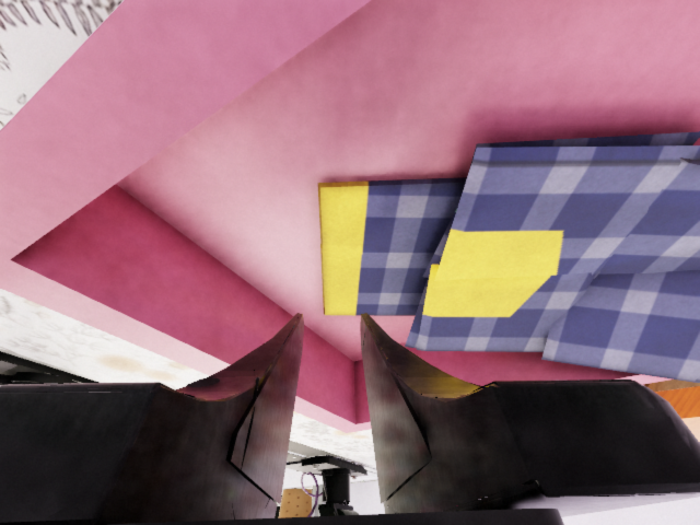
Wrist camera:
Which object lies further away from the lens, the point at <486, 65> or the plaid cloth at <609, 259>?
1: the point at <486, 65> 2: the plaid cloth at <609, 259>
2
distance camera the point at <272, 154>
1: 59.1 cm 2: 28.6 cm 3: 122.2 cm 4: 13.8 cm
4
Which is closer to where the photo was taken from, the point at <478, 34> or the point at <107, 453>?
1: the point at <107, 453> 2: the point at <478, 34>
1
